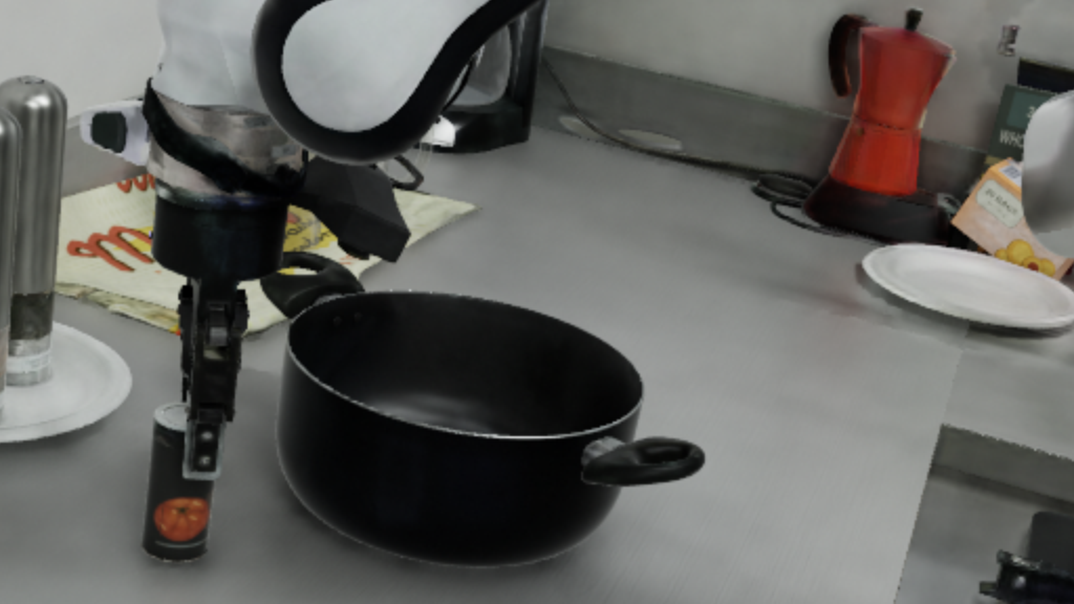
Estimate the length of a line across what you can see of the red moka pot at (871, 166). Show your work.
True size ≈ 19.1 cm
Edge pixels: (892, 27), (892, 197)
Apparent size = 197 - 27 = 170 px
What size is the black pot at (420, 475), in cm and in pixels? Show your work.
True size ≈ 25.5 cm
Edge pixels: (281, 385), (658, 483)
Apparent size = √((658 - 281)² + (483 - 385)²) = 390 px
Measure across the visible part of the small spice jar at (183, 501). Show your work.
True size ≈ 3.9 cm
Edge pixels: (147, 498), (211, 504)
Apparent size = √((211 - 147)² + (504 - 498)²) = 64 px
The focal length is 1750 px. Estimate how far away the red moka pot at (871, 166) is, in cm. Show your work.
Depth = focal length · true size / apparent size = 1750 · 19.1 / 170 = 196.6 cm
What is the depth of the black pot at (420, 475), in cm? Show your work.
Depth = focal length · true size / apparent size = 1750 · 25.5 / 390 = 114.4 cm
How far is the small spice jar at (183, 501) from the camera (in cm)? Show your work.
Depth = focal length · true size / apparent size = 1750 · 3.9 / 64 = 106.6 cm
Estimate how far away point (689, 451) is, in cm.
109.1
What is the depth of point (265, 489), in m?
1.180
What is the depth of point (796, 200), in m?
2.102
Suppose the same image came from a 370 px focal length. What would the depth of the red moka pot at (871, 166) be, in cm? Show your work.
Depth = focal length · true size / apparent size = 370 · 19.1 / 170 = 41.6 cm
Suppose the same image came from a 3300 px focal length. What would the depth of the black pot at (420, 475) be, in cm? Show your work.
Depth = focal length · true size / apparent size = 3300 · 25.5 / 390 = 215.8 cm
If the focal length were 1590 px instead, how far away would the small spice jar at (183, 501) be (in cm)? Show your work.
Depth = focal length · true size / apparent size = 1590 · 3.9 / 64 = 96.9 cm
